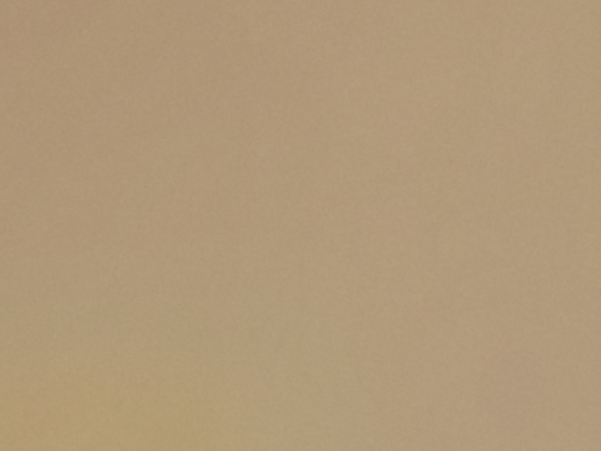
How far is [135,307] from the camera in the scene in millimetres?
170

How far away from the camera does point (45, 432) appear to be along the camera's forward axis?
0.165m

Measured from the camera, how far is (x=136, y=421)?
0.165 m

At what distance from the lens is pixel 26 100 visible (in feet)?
0.590

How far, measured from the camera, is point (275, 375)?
6.54 inches

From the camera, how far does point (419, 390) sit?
16.5 cm

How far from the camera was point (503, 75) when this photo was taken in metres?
0.178

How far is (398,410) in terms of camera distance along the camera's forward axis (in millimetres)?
164

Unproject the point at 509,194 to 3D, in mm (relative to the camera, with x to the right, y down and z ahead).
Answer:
(22, -3, 173)

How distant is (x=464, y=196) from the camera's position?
17.3cm

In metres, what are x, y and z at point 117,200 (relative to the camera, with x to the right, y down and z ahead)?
(-0.020, -0.003, 0.175)
